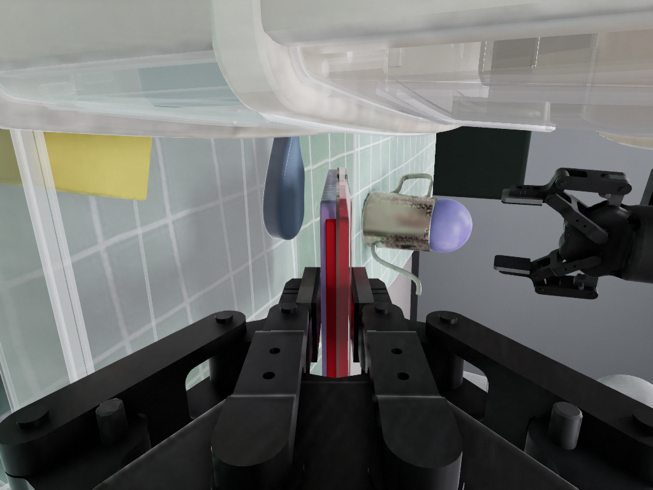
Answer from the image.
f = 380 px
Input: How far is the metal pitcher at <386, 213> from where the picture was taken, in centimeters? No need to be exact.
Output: 44
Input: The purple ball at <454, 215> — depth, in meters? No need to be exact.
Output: 0.42
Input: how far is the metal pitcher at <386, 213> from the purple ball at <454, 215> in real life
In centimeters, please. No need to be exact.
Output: 7
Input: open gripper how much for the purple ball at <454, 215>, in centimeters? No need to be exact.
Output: 5
